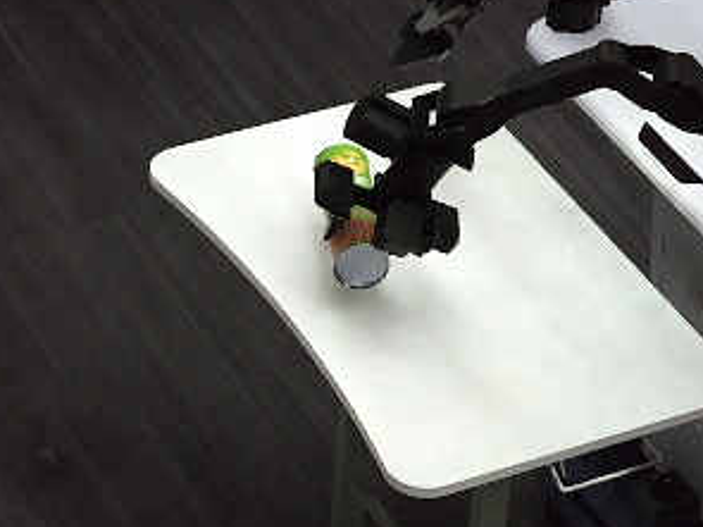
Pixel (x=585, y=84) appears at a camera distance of 4.17 m.
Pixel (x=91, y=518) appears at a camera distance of 5.06 m.
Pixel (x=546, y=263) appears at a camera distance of 4.49 m.
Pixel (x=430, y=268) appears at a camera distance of 4.46 m.
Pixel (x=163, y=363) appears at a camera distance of 5.35 m.
